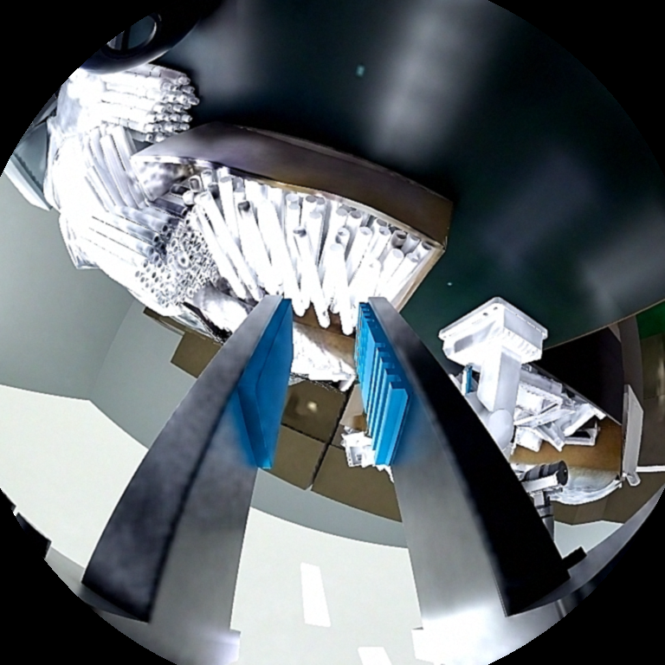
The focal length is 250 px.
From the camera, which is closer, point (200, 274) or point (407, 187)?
point (407, 187)

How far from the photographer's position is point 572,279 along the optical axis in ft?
0.499

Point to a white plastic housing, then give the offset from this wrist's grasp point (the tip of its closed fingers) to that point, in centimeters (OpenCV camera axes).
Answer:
[495, 356], offset (18.1, 2.7, 15.3)

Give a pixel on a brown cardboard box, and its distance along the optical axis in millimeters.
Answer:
(397, 195), 143 millimeters

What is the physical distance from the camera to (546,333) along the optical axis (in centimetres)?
22.7

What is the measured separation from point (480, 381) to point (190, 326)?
2.221ft

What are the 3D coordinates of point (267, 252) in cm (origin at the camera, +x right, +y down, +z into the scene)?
(-5.9, -7.2, 21.4)

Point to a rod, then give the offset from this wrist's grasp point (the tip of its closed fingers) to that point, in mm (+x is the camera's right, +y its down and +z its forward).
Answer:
(374,280), offset (31, -35, 87)

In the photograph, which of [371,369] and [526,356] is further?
[526,356]

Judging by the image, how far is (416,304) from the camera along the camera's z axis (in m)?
0.311

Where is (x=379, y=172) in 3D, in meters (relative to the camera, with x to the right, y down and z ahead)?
(0.034, -0.116, 0.157)

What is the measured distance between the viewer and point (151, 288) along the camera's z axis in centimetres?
18.7

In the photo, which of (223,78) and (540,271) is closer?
(223,78)

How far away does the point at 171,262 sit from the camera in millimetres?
188

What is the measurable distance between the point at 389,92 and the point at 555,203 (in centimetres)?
13.3

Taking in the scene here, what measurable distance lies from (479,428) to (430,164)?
17.7cm

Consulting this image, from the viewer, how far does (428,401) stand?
33 millimetres

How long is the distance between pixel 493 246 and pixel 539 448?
87.8cm

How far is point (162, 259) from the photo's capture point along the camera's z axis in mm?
181

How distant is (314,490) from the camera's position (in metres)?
1.484
